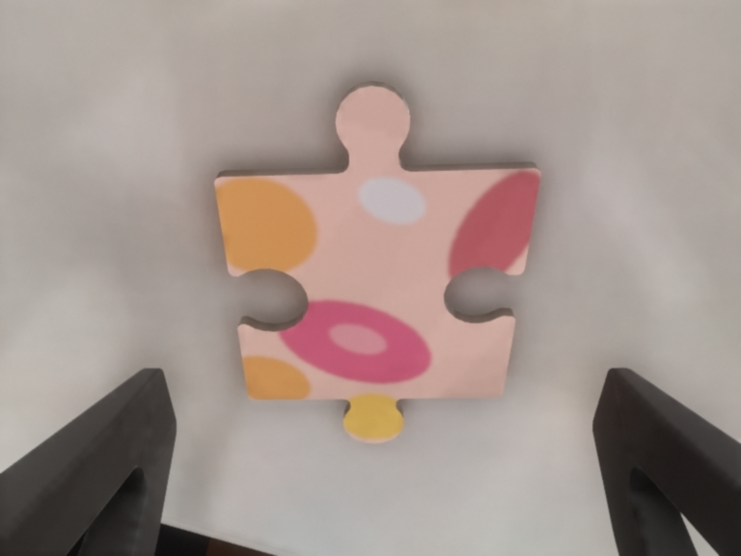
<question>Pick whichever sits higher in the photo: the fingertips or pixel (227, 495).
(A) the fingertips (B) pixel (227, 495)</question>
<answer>A</answer>
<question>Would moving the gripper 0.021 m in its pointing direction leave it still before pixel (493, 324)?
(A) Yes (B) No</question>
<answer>B</answer>
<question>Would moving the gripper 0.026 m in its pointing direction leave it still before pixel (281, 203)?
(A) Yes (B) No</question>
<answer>B</answer>
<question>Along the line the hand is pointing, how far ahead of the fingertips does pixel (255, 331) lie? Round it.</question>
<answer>0.01 m.</answer>
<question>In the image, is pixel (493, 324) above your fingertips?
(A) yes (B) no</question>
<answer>A</answer>
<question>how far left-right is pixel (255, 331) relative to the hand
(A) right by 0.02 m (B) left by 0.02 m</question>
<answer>B</answer>
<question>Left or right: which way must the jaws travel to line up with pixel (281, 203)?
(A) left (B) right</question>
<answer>A</answer>
